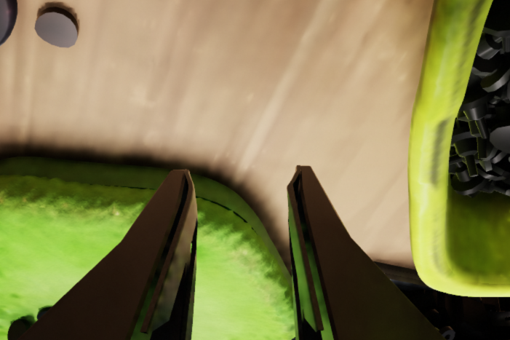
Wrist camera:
Prompt: By how much should the gripper move forward to bring its tips level with the grey disc at (66, 31)?
(a) 16 cm
(b) 8 cm
Response: b

Prompt: Is the gripper more to the left than the grey disc at (66, 31) is?
(a) Yes
(b) No
Response: b

Prompt: How far should you strafe to line up with the surface at (495, 57)?
(a) 7 cm to the left
(b) 7 cm to the right
Response: b

Prompt: Compared with the jaws, is the surface at (135, 38) on the left or the right?
(a) right
(b) left
Response: b

Prompt: After a 20 cm push forward along its pointing axis, is the end effector still shy of the surface at (135, 38)?
(a) No
(b) Yes
Response: a

